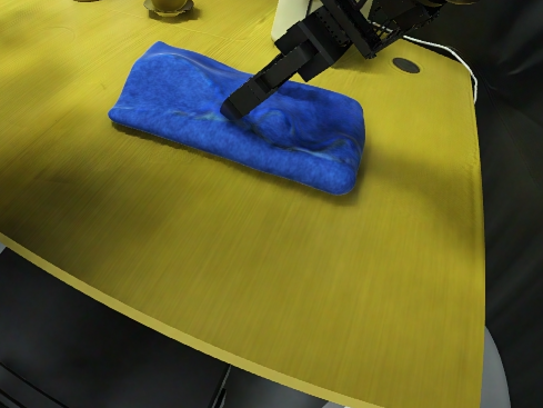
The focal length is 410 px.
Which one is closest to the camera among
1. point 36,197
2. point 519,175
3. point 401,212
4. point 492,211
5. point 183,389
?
point 36,197

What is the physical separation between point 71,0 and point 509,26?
90.4 cm

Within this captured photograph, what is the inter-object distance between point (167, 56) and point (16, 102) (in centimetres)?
22.2

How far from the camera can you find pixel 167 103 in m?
0.480

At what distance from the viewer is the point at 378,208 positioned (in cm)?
46.2

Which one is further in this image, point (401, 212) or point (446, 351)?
point (401, 212)

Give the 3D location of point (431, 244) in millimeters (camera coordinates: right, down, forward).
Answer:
(179, 46, 438)

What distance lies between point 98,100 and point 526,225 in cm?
107.0

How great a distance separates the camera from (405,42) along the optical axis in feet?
2.721

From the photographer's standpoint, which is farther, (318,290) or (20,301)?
(20,301)

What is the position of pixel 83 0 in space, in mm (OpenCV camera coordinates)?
(-391, -410, 717)

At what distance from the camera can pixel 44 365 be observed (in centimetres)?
67.2

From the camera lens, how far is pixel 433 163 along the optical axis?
540 millimetres

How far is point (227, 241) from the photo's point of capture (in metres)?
0.396

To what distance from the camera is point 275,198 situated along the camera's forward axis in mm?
445

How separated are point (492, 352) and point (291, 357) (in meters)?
1.156

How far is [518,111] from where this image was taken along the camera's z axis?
816mm
